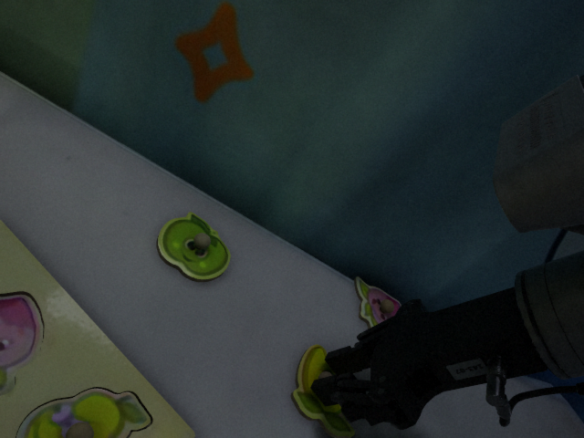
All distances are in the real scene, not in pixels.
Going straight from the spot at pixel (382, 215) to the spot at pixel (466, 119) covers 10.4 centimetres.
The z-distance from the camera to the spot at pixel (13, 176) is 32.5 centimetres.
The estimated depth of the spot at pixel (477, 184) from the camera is 36.7 centimetres.
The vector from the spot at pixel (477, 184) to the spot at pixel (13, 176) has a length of 34.0 centimetres.
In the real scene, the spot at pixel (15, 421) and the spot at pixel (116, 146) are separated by 22.7 centimetres, point to point.
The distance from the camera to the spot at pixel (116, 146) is 39.1 centimetres.
